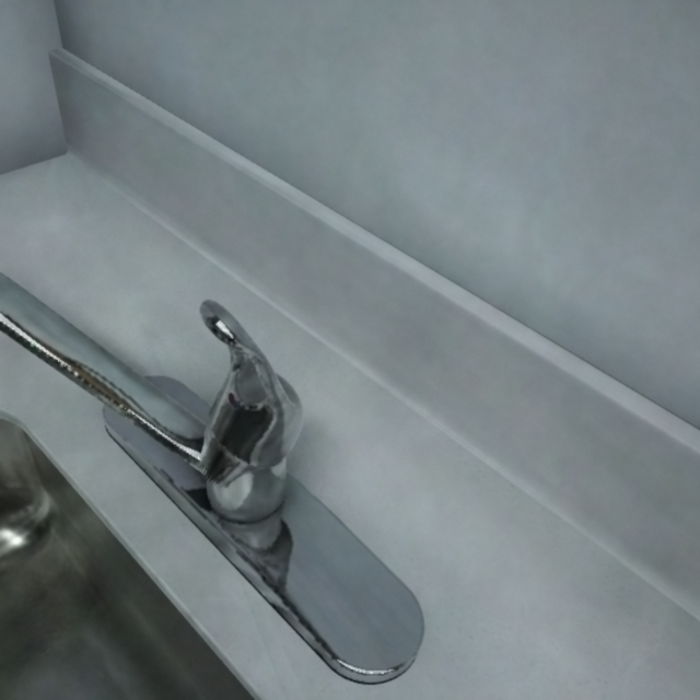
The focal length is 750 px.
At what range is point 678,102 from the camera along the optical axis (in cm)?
30.8

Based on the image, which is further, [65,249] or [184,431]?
[65,249]

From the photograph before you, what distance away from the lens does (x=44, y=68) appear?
677 millimetres

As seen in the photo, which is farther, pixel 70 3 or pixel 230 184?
pixel 70 3

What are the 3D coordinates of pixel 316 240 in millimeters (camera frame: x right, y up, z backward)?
(-23, 75, -506)

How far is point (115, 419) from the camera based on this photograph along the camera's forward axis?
0.467 metres

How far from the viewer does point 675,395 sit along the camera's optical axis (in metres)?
0.372

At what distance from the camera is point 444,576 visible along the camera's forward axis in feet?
1.357

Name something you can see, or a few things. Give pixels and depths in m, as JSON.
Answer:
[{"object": "tap lever", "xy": [255, 396], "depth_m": 0.354}, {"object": "faucet", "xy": [323, 586], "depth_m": 0.385}, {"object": "tap spout", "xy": [117, 375], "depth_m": 0.388}]

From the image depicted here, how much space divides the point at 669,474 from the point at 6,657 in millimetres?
449

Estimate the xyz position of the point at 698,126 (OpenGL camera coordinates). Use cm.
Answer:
(14.3, 9.2, -30.7)

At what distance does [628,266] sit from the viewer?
359 millimetres

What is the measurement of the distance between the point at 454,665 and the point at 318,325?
26.0 cm

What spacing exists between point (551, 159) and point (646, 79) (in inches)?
2.37

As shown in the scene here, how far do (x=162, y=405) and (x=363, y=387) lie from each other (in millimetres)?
165

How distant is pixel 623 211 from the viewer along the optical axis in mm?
348

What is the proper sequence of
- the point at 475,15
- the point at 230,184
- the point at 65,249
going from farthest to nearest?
the point at 65,249, the point at 230,184, the point at 475,15

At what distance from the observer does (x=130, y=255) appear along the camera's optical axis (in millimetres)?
618
